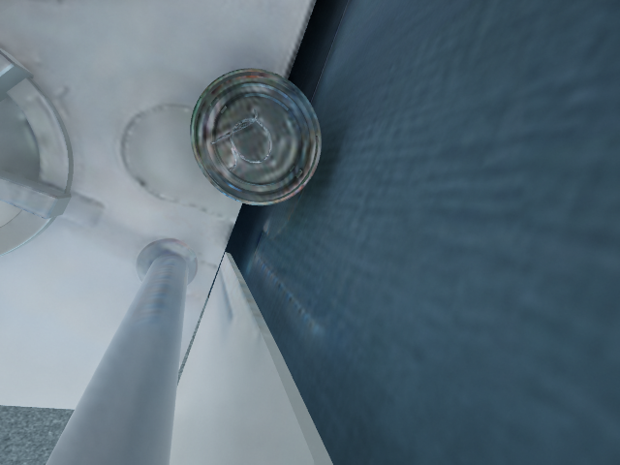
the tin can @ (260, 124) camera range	5.8in.
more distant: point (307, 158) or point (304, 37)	Point (304, 37).
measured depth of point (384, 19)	6.7in.
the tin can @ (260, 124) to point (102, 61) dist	4.7in.
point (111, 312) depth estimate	8.1in.
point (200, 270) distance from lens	8.7in.
